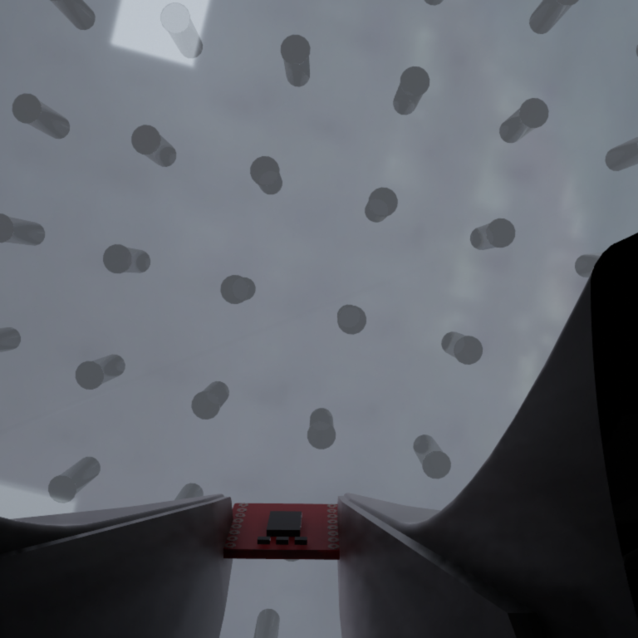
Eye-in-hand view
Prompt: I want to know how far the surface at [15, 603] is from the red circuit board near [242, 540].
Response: 6.8cm.

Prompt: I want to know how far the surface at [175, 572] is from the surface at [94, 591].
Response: 2.4cm.

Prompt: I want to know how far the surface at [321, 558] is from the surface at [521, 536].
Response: 8.1cm.

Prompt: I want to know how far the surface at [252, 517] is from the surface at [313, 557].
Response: 1.7cm.

